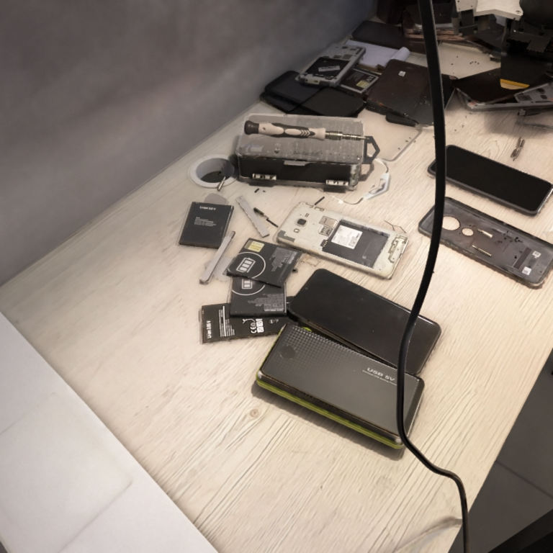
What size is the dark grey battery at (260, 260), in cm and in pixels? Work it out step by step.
Actual size ≈ 6.9 cm
Opposite edges: (238, 254), (292, 270)
Size in the image = √((292 - 238)² + (270 - 254)²) = 56 px
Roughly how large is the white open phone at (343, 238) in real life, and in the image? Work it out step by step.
Actual size ≈ 14.8 cm
Opposite edges: (286, 220), (401, 258)
Size in the image = √((401 - 286)² + (258 - 220)²) = 121 px
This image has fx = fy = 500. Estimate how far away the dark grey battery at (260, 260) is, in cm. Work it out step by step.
Distance from the camera = focal length · actual size / size in the image = 500 · 6.9 / 56 = 61.6 cm
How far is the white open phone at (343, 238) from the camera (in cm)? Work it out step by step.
Distance from the camera = focal length · actual size / size in the image = 500 · 14.8 / 121 = 61.2 cm
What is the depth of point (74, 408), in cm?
47.3
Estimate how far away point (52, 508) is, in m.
0.417
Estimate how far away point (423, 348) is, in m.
0.508
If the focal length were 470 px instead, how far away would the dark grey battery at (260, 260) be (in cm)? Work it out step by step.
Distance from the camera = focal length · actual size / size in the image = 470 · 6.9 / 56 = 57.9 cm
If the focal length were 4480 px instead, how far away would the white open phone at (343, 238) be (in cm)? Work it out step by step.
Distance from the camera = focal length · actual size / size in the image = 4480 · 14.8 / 121 = 548.0 cm
